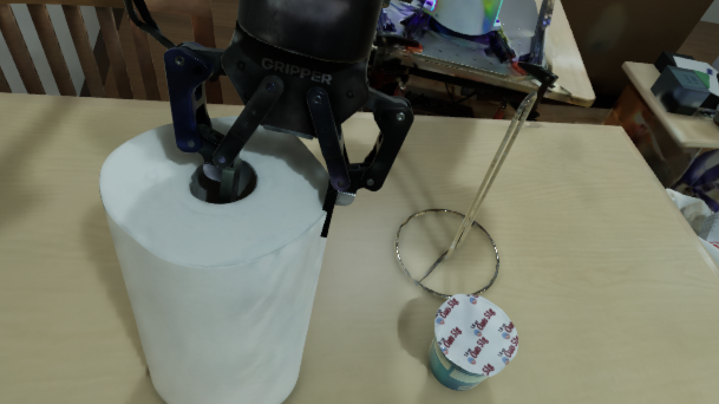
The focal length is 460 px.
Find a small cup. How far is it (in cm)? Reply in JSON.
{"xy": [469, 344], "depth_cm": 49.8}
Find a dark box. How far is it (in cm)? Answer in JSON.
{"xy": [671, 90], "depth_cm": 171.6}
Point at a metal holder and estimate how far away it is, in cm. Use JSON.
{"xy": [531, 95], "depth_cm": 45.8}
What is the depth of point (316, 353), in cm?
53.5
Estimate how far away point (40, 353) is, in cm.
46.9
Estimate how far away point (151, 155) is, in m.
0.30
